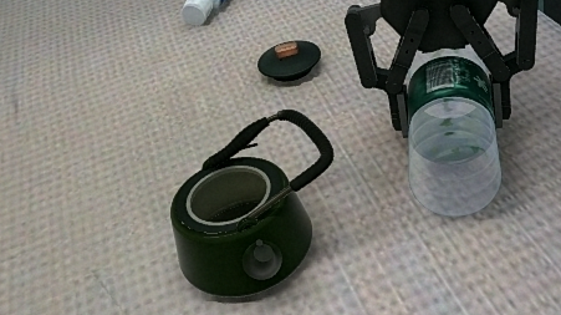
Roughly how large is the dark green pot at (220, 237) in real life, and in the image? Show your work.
True size ~ 13.6 cm
Edge pixels: (186, 279), (327, 138)
Size in the image = sqrt((327 - 186)**2 + (279 - 138)**2) = 199 px
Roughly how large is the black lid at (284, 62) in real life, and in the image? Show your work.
True size ~ 6.0 cm
Edge pixels: (260, 71), (320, 50)
Size in the image = sqrt((320 - 260)**2 + (71 - 50)**2) = 64 px
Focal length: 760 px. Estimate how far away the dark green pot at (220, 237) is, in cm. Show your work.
Distance from the camera = focal length * true size / size in the image = 760 * 13.6 / 199 = 51.9 cm
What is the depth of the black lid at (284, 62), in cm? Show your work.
Distance from the camera = focal length * true size / size in the image = 760 * 6.0 / 64 = 71.2 cm
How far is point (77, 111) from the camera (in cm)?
75.1
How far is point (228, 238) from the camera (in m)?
0.487
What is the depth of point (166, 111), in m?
0.718
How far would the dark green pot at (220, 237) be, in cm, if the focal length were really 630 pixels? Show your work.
Distance from the camera = focal length * true size / size in the image = 630 * 13.6 / 199 = 43.1 cm
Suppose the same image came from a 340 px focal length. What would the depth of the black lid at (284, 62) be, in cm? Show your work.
Distance from the camera = focal length * true size / size in the image = 340 * 6.0 / 64 = 31.9 cm
